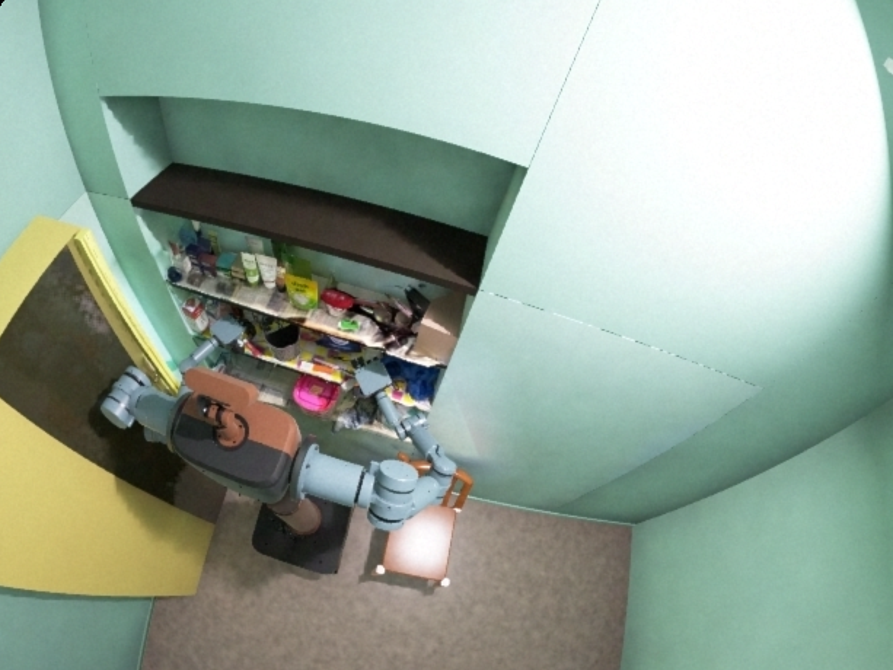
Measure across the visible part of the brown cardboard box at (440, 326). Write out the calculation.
Physical size ~ 20.2 cm
Edges: (430, 358), (451, 294)
Apparent size = sqrt((451 - 430)**2 + (358 - 294)**2) = 67 px
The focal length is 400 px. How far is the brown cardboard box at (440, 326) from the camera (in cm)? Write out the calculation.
Distance = focal length * physical size / apparent size = 400 * 20.2 / 67 = 120.6 cm
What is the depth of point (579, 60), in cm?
49.3
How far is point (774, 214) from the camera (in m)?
0.61
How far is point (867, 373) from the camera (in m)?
0.89
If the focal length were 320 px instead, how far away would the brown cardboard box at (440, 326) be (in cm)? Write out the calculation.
Distance = focal length * physical size / apparent size = 320 * 20.2 / 67 = 96.5 cm
